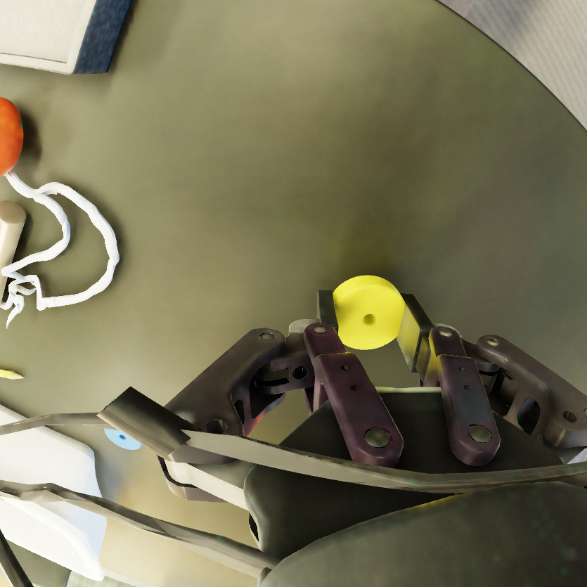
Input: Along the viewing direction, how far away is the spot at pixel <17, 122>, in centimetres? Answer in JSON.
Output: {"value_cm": 12.9}
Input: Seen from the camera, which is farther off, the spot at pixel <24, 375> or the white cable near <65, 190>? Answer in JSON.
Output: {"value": "spot at pixel <24, 375>"}
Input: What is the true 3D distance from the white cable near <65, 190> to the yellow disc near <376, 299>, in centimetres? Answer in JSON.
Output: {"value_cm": 17.0}
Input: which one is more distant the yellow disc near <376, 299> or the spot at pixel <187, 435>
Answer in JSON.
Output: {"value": "yellow disc near <376, 299>"}
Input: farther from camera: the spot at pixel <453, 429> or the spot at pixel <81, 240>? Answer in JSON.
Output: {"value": "spot at pixel <81, 240>"}
